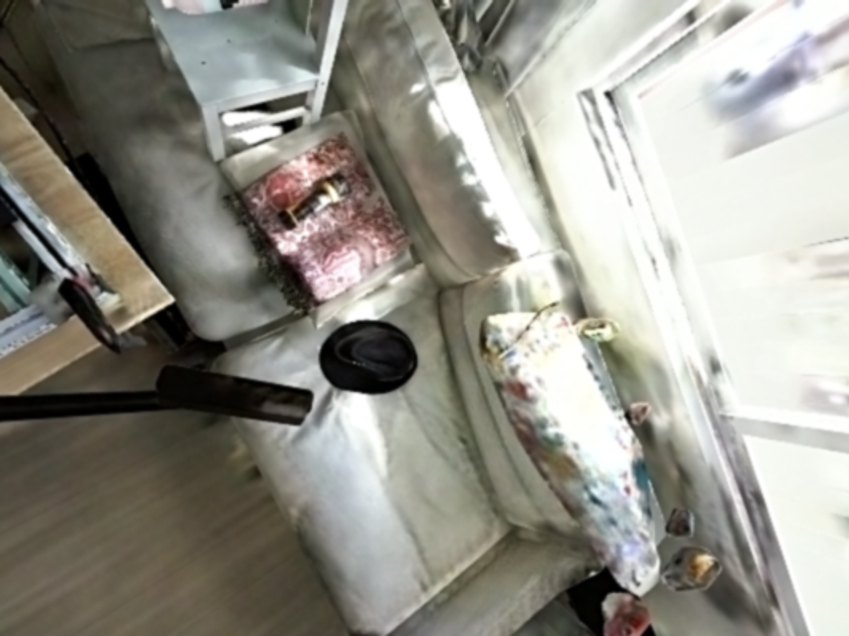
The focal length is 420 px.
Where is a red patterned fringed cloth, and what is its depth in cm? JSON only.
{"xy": [344, 236], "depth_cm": 109.1}
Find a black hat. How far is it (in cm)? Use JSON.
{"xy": [362, 349], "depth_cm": 110.2}
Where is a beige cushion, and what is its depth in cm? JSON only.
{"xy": [277, 150], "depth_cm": 109.6}
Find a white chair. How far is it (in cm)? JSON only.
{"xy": [263, 61], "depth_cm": 88.2}
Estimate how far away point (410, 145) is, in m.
1.065
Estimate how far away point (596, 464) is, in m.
0.975
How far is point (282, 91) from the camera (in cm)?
92.9
